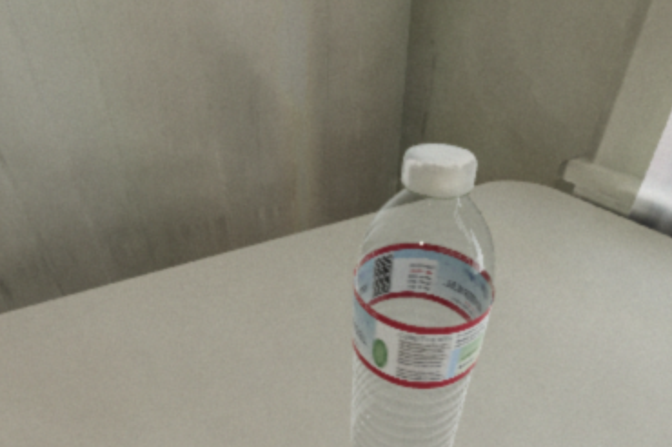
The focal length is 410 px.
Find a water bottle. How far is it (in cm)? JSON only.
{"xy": [451, 249], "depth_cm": 15.2}
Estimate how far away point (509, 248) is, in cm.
47.6
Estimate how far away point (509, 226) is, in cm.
52.1
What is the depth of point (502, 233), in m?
0.50
